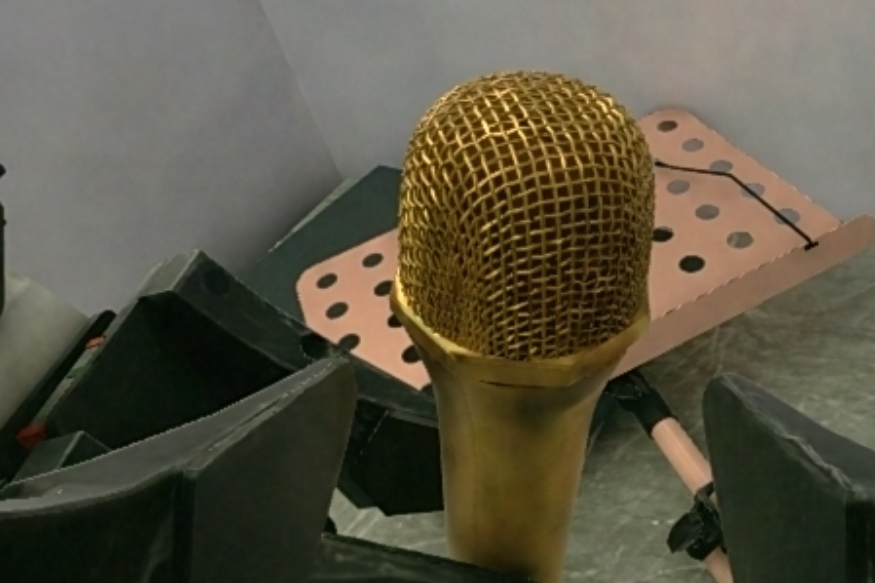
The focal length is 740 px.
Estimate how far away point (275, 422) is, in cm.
11.1
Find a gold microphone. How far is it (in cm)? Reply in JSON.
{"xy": [546, 338], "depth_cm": 12.1}
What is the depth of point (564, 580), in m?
0.497
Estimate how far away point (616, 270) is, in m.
0.119
